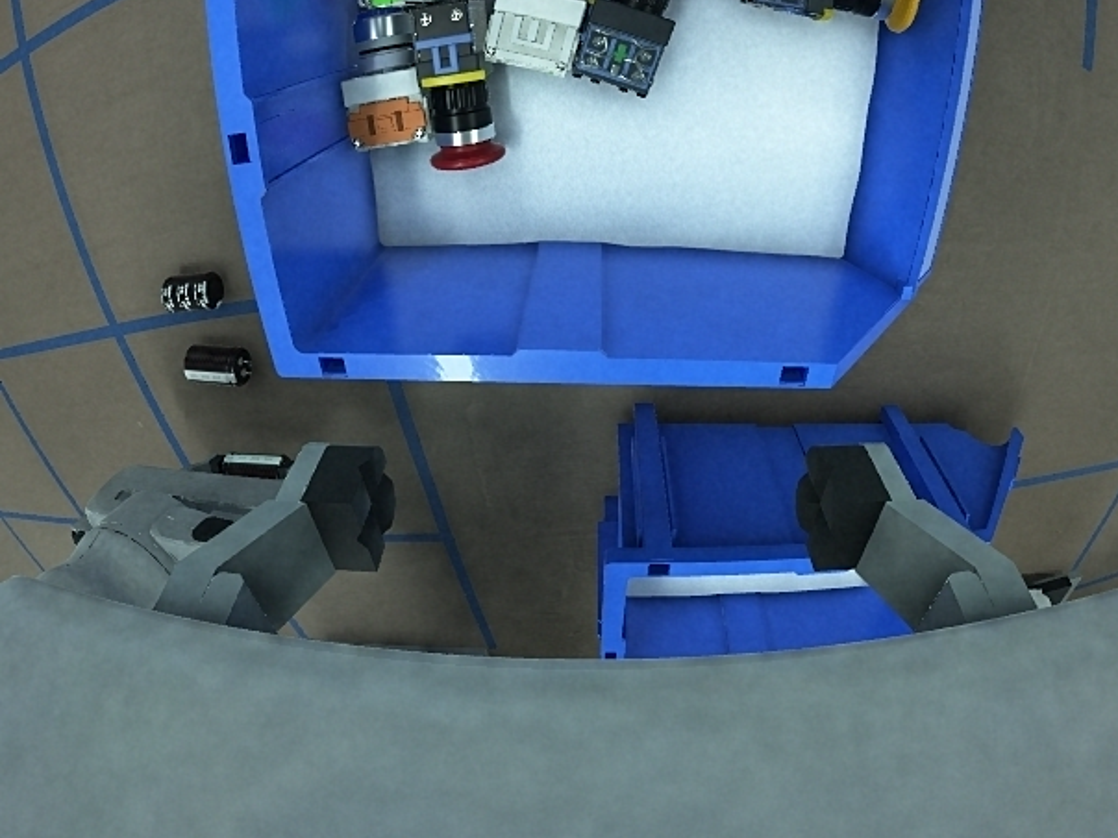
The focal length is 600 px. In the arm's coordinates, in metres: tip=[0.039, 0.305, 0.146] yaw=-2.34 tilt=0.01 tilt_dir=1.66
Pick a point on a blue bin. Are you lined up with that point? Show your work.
Blue bin: at (600, 320)
Spot straight below the gripper: (596, 164)
Gap right in the image: about 0.002 m
Gap up in the image: about -0.045 m
Image right, in the arm's axes = (cos(yaw), sin(yaw)) = (cos(-2.34), sin(-2.34)) = (-0.696, -0.718)
Image up, in the arm's axes = (-sin(yaw), cos(yaw)) = (0.718, -0.696)
Move = gap right * image right + gap up * image up = 0.002 * (-0.696, -0.718) + (-0.045) * (0.718, -0.696) = (-0.034, 0.030) m
New position = tip + move = (0.039, 0.305) + (-0.034, 0.030) = (0.005, 0.335) m
Length of the move = sqrt((-0.034)^2 + 0.030^2) = 0.045 m
Lined up (within 0.02 m)? 0.045 >= 0.02, so no
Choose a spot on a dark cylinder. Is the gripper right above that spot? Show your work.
Dark cylinder: at (232, 374)
Spot straight below the gripper: (596, 164)
Gap right in the image: about -0.256 m
Gap up in the image: about -0.132 m
Image right, in the arm's axes = (cos(yaw), sin(yaw)) = (cos(-2.34), sin(-2.34)) = (-0.696, -0.718)
Image up, in the arm's axes = (-sin(yaw), cos(yaw)) = (0.718, -0.696)
Move = gap right * image right + gap up * image up = -0.256 * (-0.696, -0.718) + (-0.132) * (0.718, -0.696) = (0.083, 0.276) m
New position = tip + move = (0.039, 0.305) + (0.083, 0.276) = (0.122, 0.581) m
Length of the move = sqrt(0.083^2 + 0.276^2) = 0.288 m
Lined up (within 0.02 m)? 0.288 >= 0.02, so no
